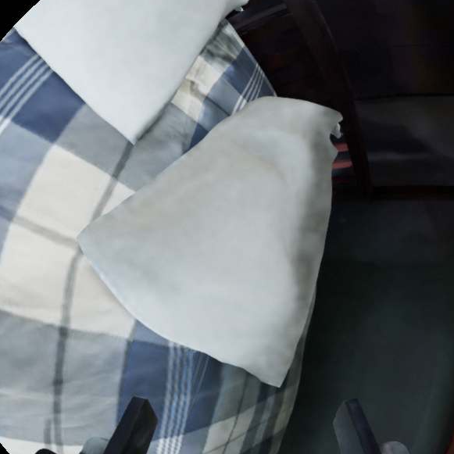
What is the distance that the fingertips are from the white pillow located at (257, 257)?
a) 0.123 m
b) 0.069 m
a

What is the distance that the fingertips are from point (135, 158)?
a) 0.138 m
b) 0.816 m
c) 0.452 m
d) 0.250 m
d

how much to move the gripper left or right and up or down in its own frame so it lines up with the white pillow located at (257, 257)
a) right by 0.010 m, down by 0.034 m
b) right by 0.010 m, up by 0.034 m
b

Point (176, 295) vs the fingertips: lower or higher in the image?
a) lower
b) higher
b

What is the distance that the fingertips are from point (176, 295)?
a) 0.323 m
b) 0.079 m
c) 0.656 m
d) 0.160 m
b

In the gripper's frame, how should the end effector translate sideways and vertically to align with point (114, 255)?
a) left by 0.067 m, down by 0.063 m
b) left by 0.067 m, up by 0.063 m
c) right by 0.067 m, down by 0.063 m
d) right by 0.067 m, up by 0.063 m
b

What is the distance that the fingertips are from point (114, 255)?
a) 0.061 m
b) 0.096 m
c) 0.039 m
b

